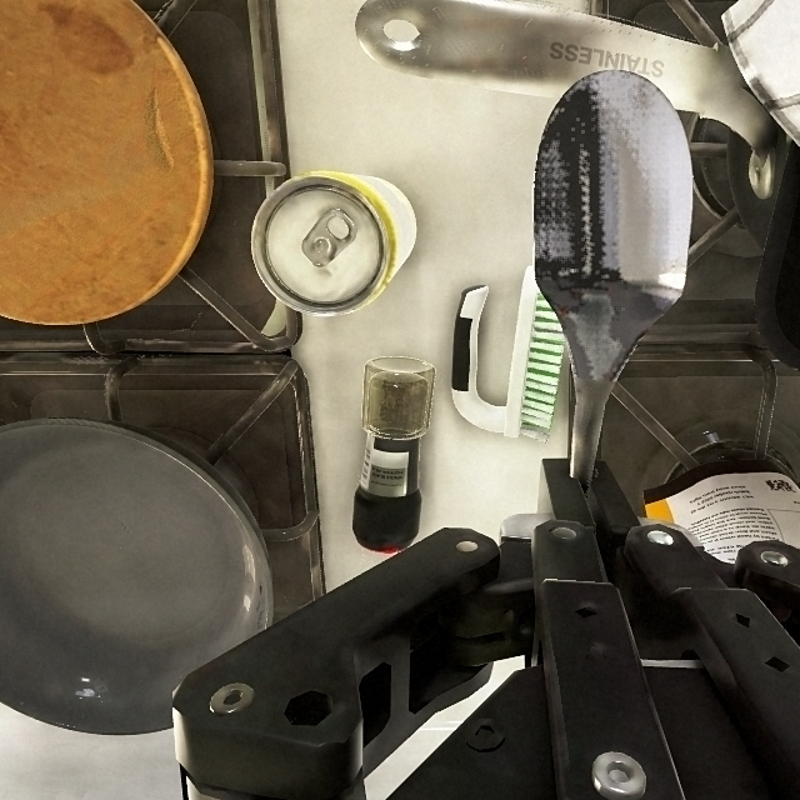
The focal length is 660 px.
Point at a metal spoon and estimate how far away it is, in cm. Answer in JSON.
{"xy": [608, 176], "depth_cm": 13.2}
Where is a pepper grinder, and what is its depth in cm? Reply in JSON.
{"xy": [376, 508], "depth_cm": 40.3}
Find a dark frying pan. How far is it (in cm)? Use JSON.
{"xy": [80, 594], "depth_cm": 42.1}
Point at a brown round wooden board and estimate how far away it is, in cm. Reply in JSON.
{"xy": [91, 173], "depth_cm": 33.6}
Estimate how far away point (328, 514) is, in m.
0.45
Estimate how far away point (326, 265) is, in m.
0.26
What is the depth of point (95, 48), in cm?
31.8
